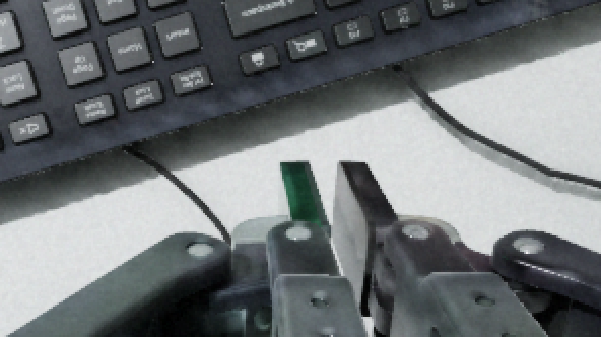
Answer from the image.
i need the depth for pixel (181,161)
Report lengths in inches.
Answer:
That's 11.8 in.
My fingers vs pixel (181,161): how far apart, left to right, in inches?
Answer:
1.5 in to the left.
